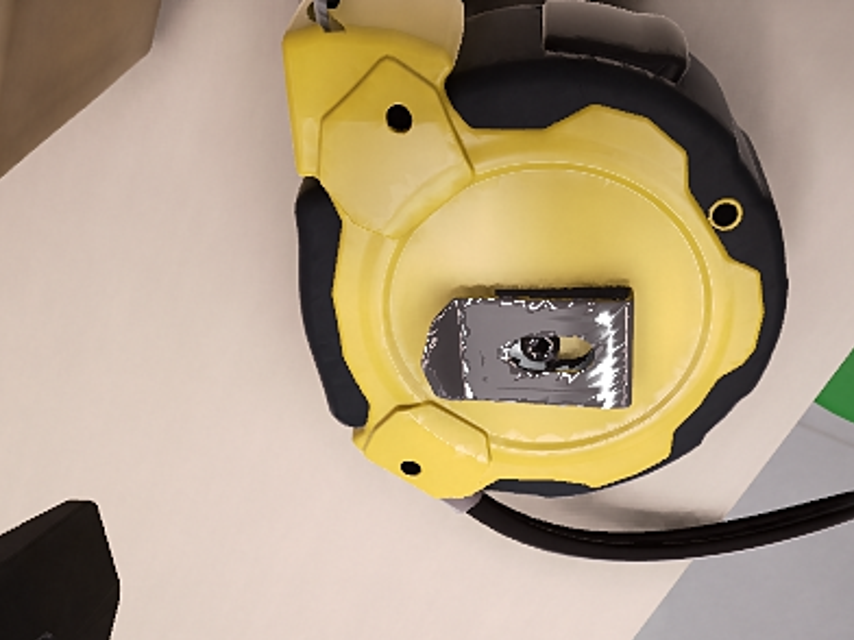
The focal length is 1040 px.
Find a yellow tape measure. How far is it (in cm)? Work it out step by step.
Position in the image: (532, 170)
Opposite edges: (309, 350), (772, 196)
Apparent size = √((772 - 309)² + (350 - 196)²) = 488 px
Actual size ≈ 8.5 cm
Distance from the camera = focal length × actual size / apparent size = 1040 × 8.5 / 488 = 18.1 cm
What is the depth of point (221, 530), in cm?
26.2
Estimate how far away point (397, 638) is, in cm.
28.3
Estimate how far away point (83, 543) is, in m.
0.109
